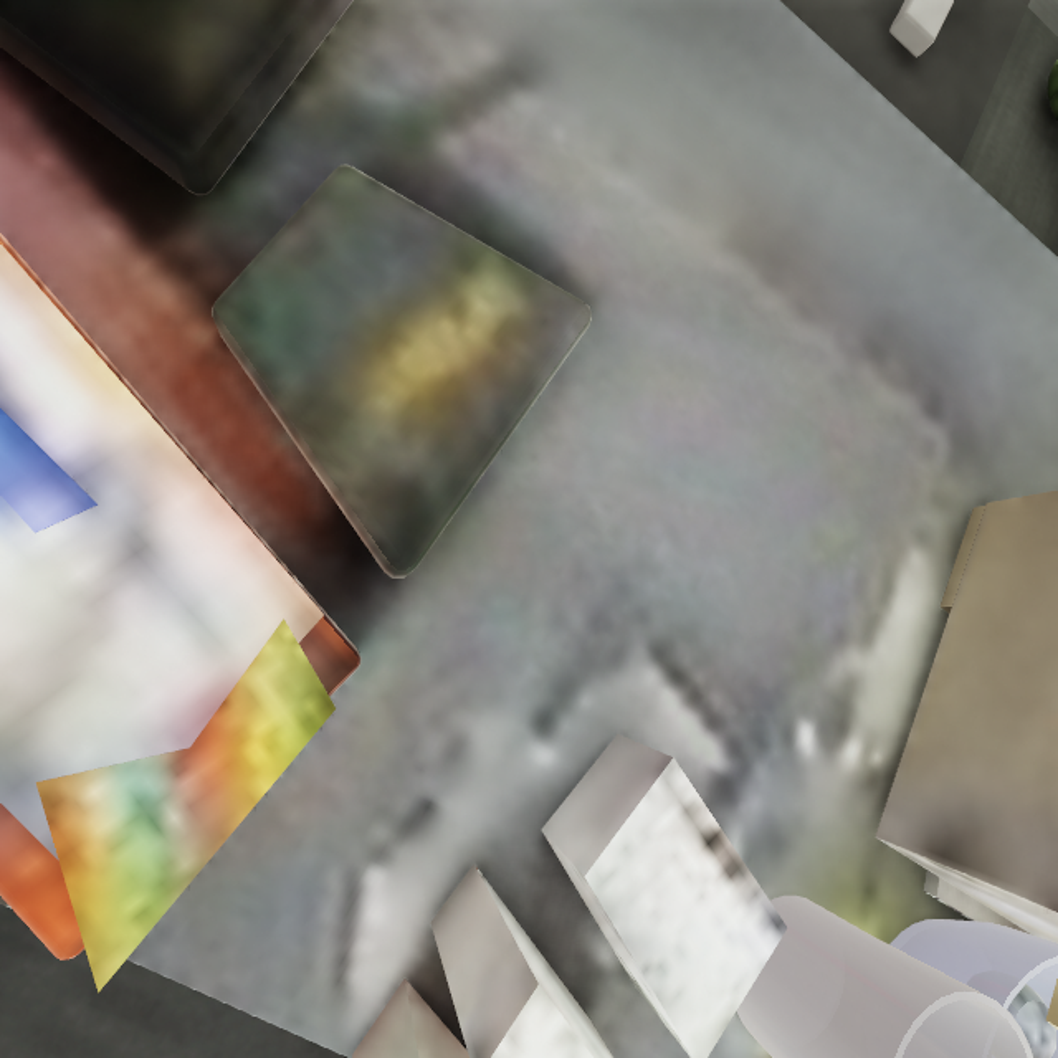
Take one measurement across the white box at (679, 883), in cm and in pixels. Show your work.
Real size: about 6.8 cm
Edges: (605, 933), (733, 848)
Size in pixels = sqrt((733 - 605)^2 + (933 - 848)^2) = 154 px
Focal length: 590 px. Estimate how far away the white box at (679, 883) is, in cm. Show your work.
Distance = focal length * real size / size in pixels = 590 * 6.8 / 154 = 26.1 cm
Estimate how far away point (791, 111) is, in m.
0.41
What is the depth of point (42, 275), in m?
0.26
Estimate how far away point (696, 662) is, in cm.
32.2
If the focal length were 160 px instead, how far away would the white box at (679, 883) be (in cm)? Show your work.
Distance = focal length * real size / size in pixels = 160 * 6.8 / 154 = 7.1 cm
